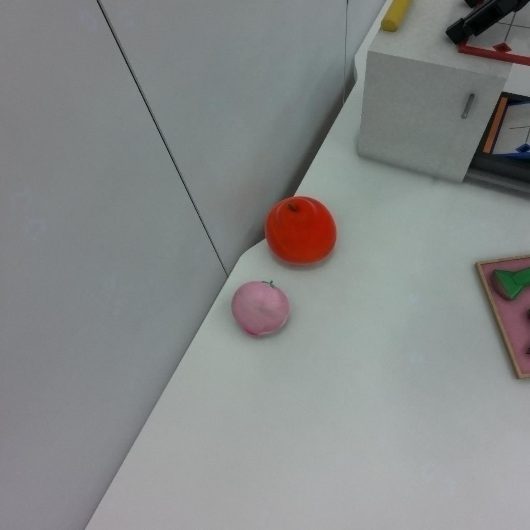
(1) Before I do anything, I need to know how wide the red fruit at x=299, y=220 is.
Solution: approximately 8.7 centimeters
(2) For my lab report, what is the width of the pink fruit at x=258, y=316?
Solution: approximately 6.3 centimeters
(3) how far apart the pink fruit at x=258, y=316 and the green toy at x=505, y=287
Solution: approximately 28.7 centimeters
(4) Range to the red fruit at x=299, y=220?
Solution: approximately 49.4 centimeters
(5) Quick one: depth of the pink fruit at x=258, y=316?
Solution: approximately 47.8 centimeters
